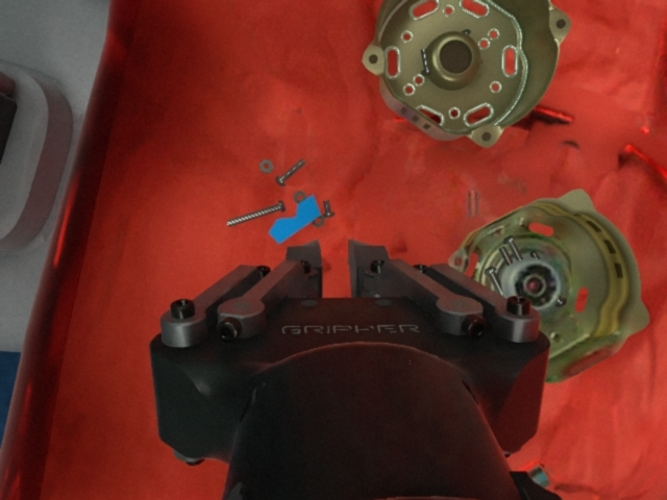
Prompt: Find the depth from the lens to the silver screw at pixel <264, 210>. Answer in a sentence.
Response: The camera sees the silver screw at pixel <264, 210> at a depth of 10.0 in.

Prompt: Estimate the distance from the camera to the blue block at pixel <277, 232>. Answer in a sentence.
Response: Along the camera's viewing axis, the blue block at pixel <277, 232> is 9.9 in out.

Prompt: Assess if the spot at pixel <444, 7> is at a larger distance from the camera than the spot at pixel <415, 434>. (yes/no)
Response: Yes

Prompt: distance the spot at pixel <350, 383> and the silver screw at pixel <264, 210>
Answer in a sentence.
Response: Between the spot at pixel <350, 383> and the silver screw at pixel <264, 210>, the distance is 7.1 in.

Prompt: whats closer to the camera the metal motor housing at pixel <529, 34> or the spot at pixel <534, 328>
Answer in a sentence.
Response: For the metal motor housing at pixel <529, 34> versus the spot at pixel <534, 328>, closer to the camera is the spot at pixel <534, 328>.

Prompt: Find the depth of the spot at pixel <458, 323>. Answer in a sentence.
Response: Relative to the camera, the spot at pixel <458, 323> sits at a depth of 4.8 in.

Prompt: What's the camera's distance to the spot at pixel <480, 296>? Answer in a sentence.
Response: The distance from the camera to the spot at pixel <480, 296> is 5.2 in.

